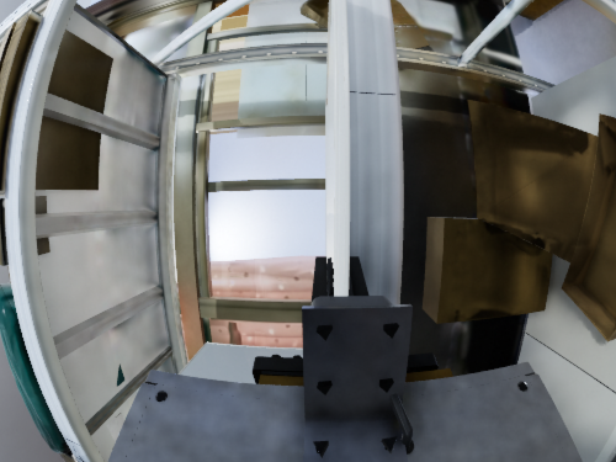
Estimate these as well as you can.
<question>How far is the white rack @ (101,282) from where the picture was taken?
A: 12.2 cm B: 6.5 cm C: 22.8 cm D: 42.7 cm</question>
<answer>D: 42.7 cm</answer>
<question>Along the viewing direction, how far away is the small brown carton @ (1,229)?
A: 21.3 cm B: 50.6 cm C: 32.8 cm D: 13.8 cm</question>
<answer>A: 21.3 cm</answer>
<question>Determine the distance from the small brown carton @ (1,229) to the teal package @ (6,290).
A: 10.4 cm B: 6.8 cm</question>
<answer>A: 10.4 cm</answer>
